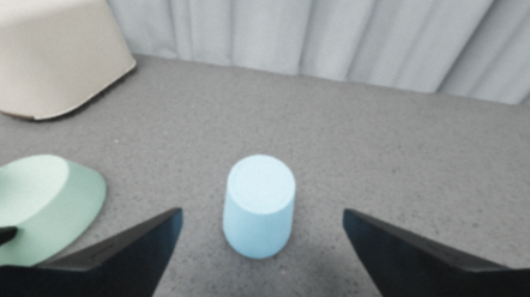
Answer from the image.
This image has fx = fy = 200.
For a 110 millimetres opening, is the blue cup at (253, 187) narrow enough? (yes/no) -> Yes
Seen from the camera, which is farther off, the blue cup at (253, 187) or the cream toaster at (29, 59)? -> The cream toaster
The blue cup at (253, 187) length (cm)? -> 9.7 centimetres
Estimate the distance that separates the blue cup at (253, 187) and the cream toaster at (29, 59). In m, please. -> 0.356 metres
